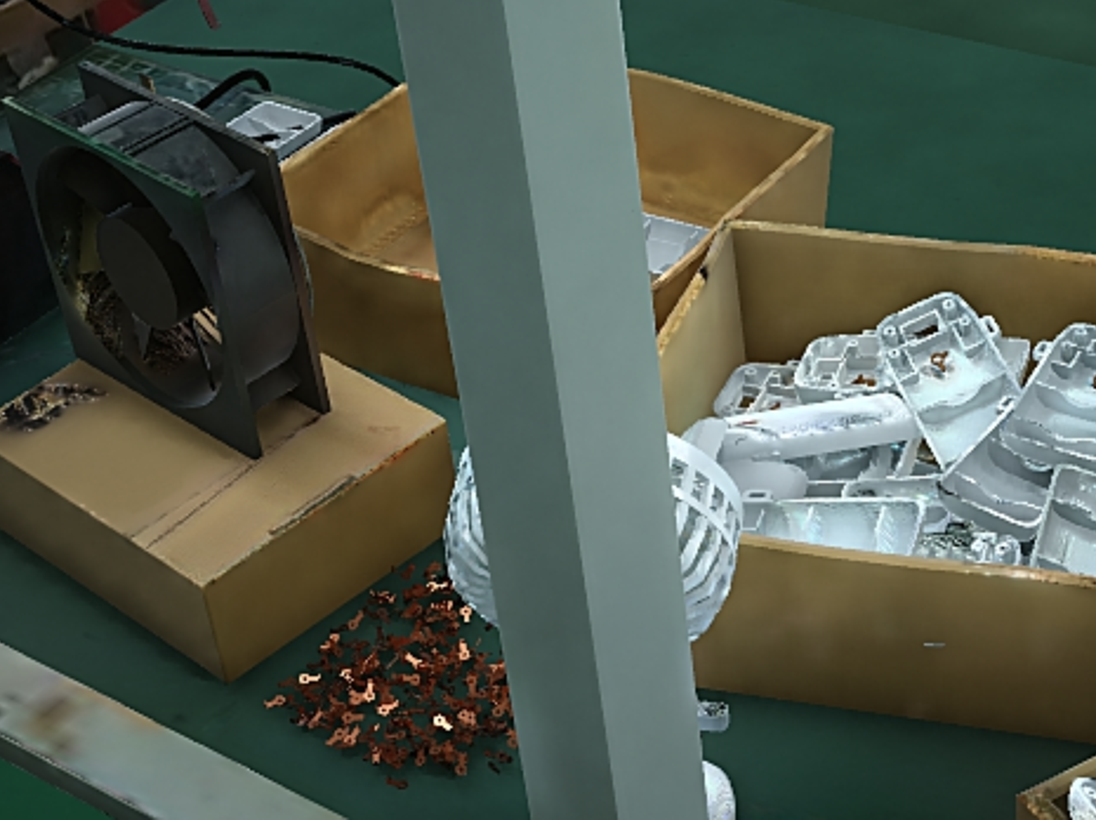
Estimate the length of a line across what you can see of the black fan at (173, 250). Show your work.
Physical span ≈ 14.7 cm
Edge pixels: (125, 80), (230, 447)
Span in pixels = √((230 − 125)² + (447 − 80)²) = 382 px
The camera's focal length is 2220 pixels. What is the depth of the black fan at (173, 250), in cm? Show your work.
Depth = focal length × physical span / span in pixels = 2220 × 14.7 / 382 = 85.4 cm
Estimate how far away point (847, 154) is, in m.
2.619
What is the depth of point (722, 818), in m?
0.722
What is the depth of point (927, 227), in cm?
246.6
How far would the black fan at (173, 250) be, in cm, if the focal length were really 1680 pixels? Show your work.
Depth = focal length × physical span / span in pixels = 1680 × 14.7 / 382 = 64.6 cm
